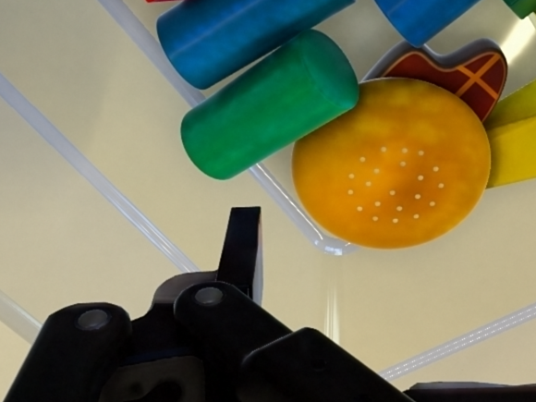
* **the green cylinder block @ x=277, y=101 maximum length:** 65 millimeters
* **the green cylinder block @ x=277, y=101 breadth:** 29 millimeters
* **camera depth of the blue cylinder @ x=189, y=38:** 211 millimeters
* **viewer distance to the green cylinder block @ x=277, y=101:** 211 millimeters
